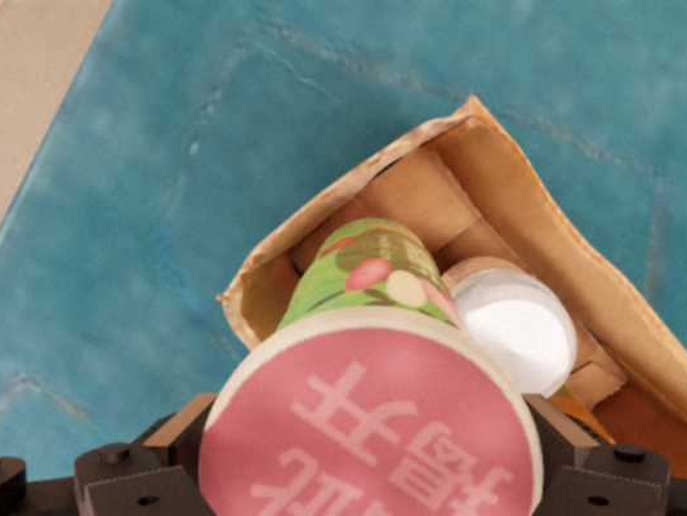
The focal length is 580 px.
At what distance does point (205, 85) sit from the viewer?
1.217ft

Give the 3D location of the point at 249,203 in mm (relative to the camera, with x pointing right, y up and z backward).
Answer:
(-62, 36, -382)

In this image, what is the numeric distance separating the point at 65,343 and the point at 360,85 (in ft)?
0.867

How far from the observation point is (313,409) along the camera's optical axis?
11.2cm

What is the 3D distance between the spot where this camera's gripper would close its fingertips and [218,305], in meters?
0.269

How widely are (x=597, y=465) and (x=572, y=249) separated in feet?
0.556

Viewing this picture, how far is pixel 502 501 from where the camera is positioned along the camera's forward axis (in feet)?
0.371

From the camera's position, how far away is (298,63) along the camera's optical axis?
366 mm

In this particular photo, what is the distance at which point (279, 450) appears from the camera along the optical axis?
0.374 ft

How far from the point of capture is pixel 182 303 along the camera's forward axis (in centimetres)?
39.5

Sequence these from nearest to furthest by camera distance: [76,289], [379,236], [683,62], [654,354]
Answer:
[379,236] < [654,354] < [683,62] < [76,289]

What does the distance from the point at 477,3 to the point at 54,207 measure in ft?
0.988

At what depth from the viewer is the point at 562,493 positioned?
7.1 centimetres

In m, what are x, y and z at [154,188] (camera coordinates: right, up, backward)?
(-0.124, 0.045, -0.383)

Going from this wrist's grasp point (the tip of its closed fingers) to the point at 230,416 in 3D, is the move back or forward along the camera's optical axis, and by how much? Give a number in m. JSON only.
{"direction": "back", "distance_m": 0.028}

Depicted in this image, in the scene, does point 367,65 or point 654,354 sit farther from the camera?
point 367,65

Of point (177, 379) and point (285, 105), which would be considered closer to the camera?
point (285, 105)

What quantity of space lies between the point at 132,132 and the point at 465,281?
0.233 m

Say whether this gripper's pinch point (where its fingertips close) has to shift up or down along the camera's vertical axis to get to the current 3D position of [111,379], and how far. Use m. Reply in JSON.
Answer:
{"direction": "down", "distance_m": 0.042}

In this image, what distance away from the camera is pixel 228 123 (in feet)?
1.227

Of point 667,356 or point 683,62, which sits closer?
point 667,356

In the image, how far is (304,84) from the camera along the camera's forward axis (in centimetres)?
36.8

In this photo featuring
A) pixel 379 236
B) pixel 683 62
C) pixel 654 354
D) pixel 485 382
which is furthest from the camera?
pixel 683 62

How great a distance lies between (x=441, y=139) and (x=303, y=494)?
8.17 inches

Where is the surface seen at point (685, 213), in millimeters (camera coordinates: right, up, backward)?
(223, 29, -370)

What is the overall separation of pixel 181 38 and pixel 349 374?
0.319 metres

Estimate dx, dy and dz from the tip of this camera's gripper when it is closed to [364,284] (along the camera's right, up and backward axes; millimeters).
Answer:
(-1, 36, -11)
